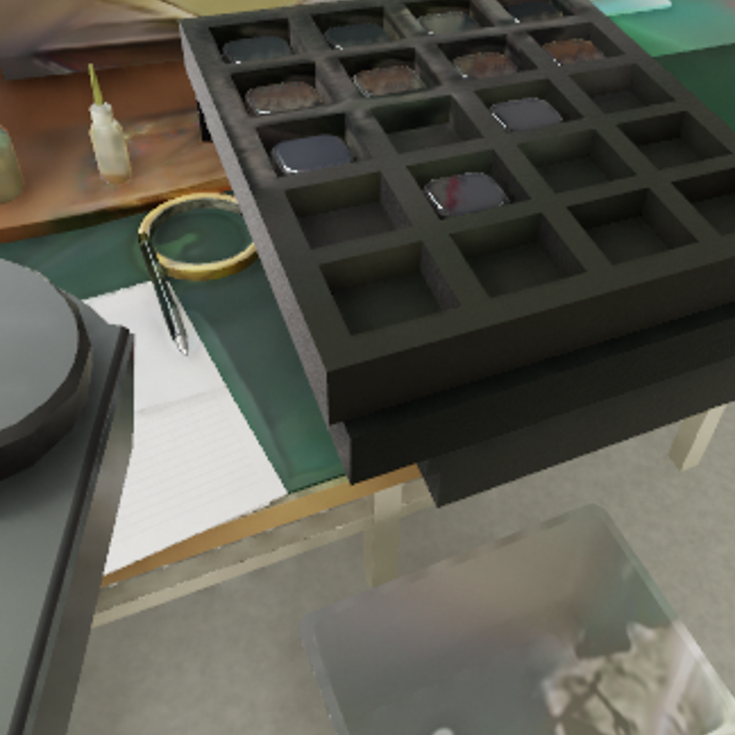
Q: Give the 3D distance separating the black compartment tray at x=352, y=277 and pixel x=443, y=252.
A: 49 millimetres
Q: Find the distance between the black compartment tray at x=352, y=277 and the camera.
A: 447 millimetres
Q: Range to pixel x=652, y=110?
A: 540 millimetres
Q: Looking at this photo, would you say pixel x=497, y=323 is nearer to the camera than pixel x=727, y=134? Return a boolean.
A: true
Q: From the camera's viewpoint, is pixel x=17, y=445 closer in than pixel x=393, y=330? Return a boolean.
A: true
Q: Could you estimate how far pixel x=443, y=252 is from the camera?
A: 440 millimetres
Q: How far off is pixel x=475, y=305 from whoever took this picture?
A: 414 millimetres
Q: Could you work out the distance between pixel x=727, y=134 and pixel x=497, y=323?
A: 241 millimetres
